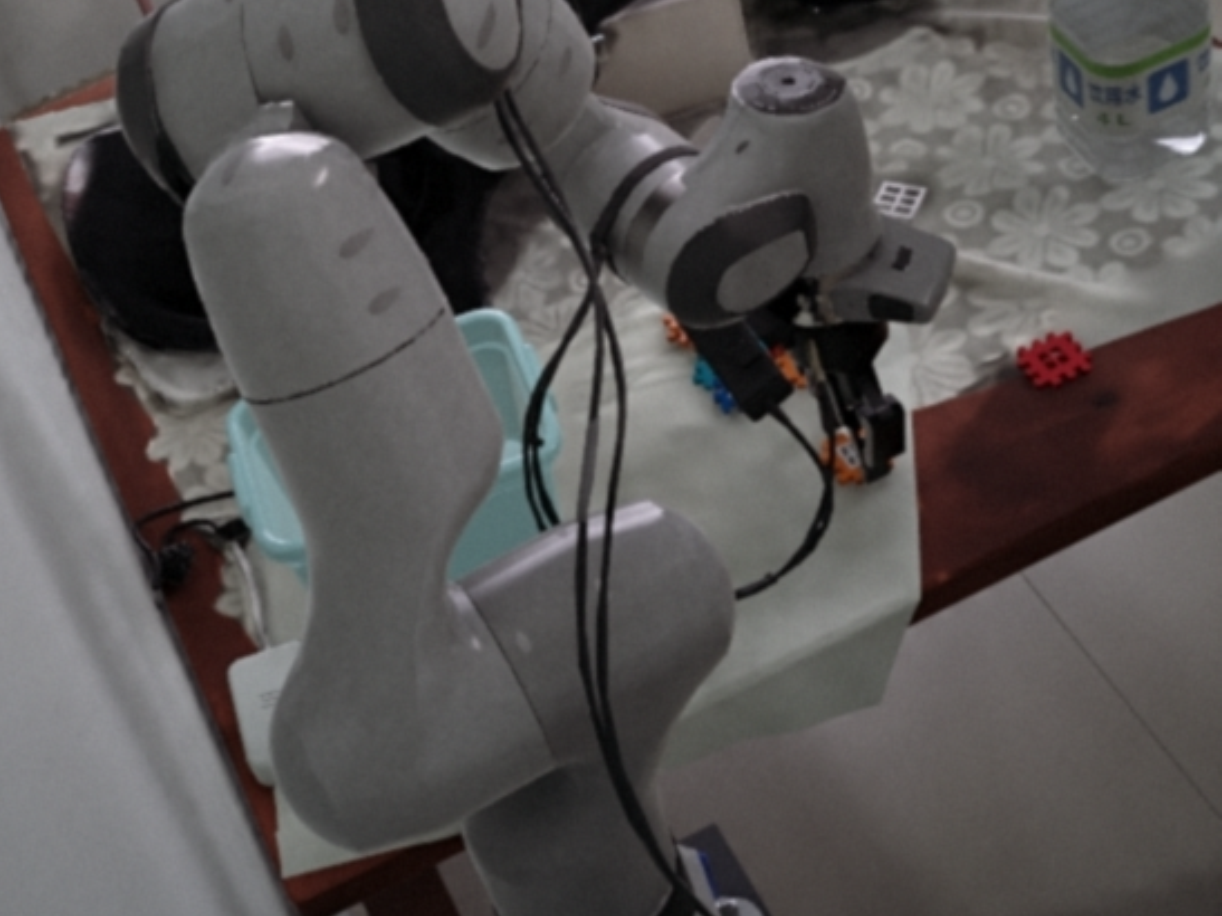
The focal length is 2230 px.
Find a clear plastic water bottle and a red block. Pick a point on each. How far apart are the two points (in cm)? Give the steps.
Clear plastic water bottle: pixel (1104, 79), depth ≈ 169.8 cm
Red block: pixel (1039, 369), depth ≈ 166.3 cm
Gap in the image plane ≈ 23.0 cm
Depth gap = 169.8 - 166.3 = 3.5 cm
Distance = √(gap in the image plane² + depth gap²) = √(23.0² + 3.5²) = 23.3 cm
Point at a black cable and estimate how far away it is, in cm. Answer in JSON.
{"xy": [184, 552], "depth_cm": 172.2}
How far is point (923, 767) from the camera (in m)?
2.439
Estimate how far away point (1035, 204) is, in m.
1.787
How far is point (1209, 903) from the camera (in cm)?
225.7
